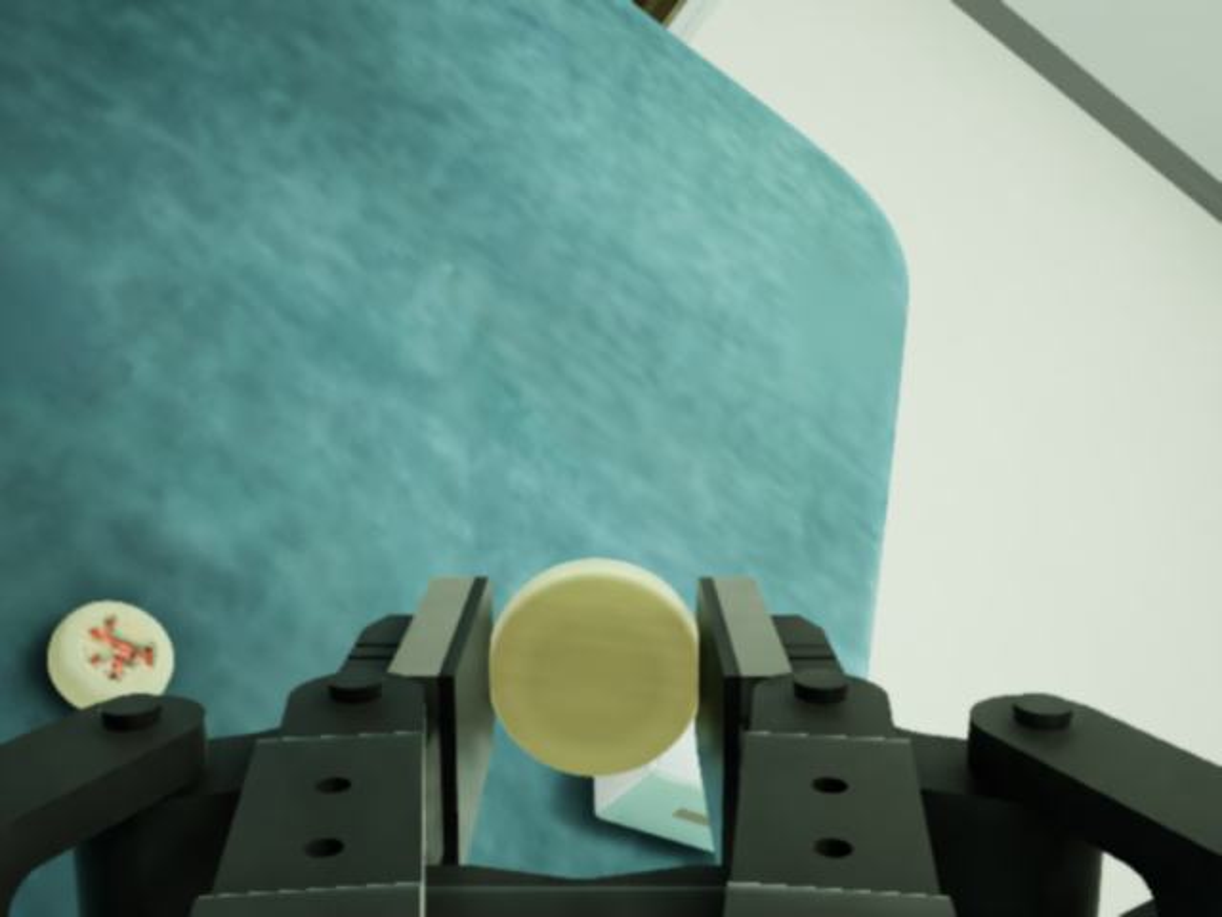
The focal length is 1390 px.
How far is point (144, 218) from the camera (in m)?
0.40
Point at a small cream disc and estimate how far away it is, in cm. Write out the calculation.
Pixel: (107, 640)
Edges: (47, 662), (169, 641)
Size in pixels = sqrt((169 - 47)^2 + (662 - 641)^2) = 124 px
Physical size ≈ 2.6 cm
Distance = focal length * physical size / size in pixels = 1390 * 2.6 / 124 = 29.1 cm
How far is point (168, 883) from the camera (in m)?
0.12
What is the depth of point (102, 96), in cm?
42.3
